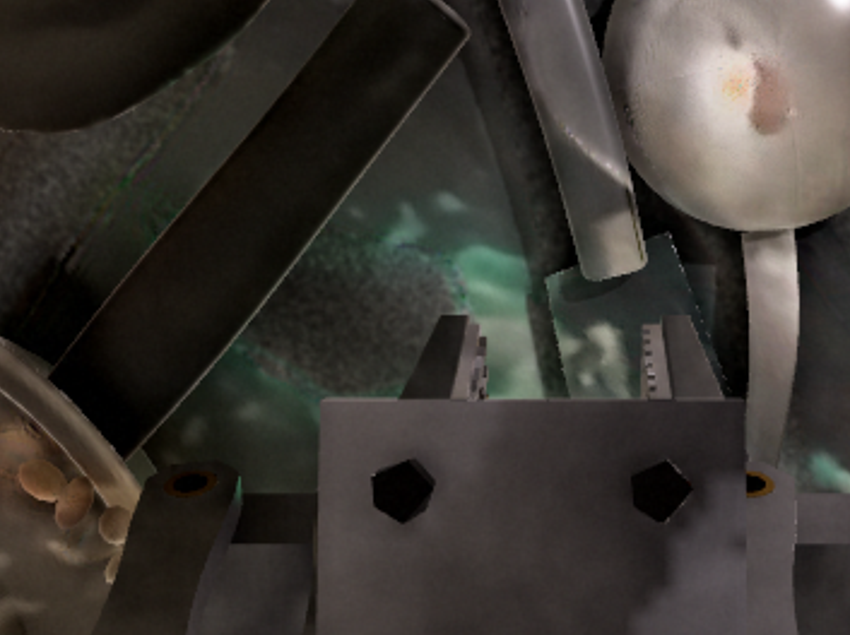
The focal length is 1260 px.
what's the side-to-side gap from the fingers to the kitchen utensil at (x=403, y=61) 3.6 cm to the left
For alignment with the steel ladle at (x=716, y=85), would you move the gripper left or right? right
Teleop check — nudging the hand 30 cm forward, would it still be short of the steel ladle at (x=716, y=85)? (Y/N) N
Forward distance along the gripper's pointing direction, fingertips to the kitchen utensil at (x=403, y=61)? 8.4 cm
After a 20 cm push forward along its pointing axis, is the end effector still shy of the spot at pixel (x=668, y=73)? (Y/N) N
Does the spot at pixel (x=668, y=73) sit on the left-hand side of the gripper in this picture? (Y/N) N
